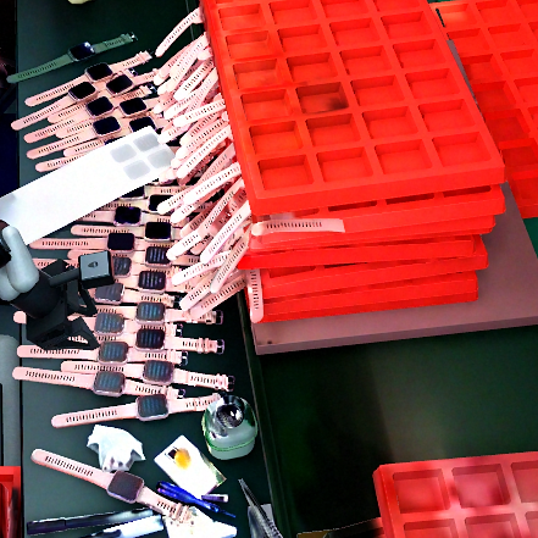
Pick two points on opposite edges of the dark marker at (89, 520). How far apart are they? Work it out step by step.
Real span ≈ 16.4 cm
Edge pixels: (27, 528), (152, 514)
Apparent span = √((152 − 27)² + (528 − 514)²) = 126 px
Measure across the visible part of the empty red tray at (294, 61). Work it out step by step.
Real span ≈ 33.4 cm
Edge pixels: (223, 99), (458, 67)
Apparent span = √((458 − 223)² + (99 − 67)²) = 237 px
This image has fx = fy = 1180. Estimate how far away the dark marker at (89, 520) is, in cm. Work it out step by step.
Depth = focal length × real span / apparent span = 1180 × 16.4 / 126 = 153.6 cm
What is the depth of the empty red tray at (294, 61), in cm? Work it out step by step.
Depth = focal length × real span / apparent span = 1180 × 33.4 / 237 = 166.3 cm
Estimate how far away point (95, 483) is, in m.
1.594
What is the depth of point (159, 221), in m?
1.882
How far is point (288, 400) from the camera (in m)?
1.682
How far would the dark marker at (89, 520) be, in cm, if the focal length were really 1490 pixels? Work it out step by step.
Depth = focal length × real span / apparent span = 1490 × 16.4 / 126 = 193.9 cm
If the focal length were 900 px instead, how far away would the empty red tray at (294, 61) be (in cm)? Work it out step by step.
Depth = focal length × real span / apparent span = 900 × 33.4 / 237 = 126.8 cm
